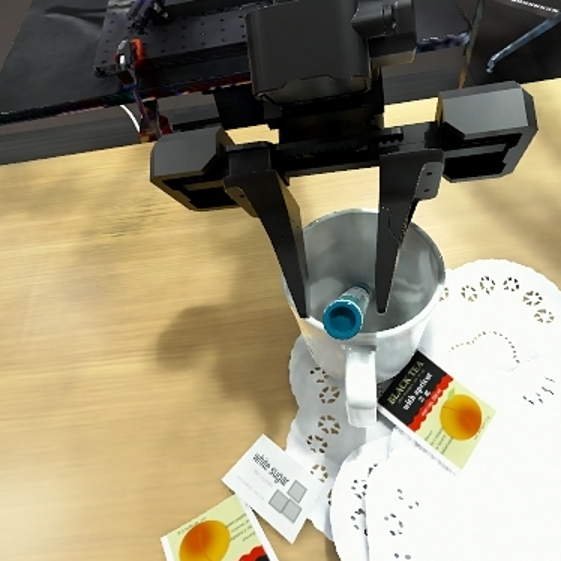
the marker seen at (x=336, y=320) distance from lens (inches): 9.4
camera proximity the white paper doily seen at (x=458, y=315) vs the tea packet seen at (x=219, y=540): tea packet
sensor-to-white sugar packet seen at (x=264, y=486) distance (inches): 11.8
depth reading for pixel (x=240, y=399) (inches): 13.3
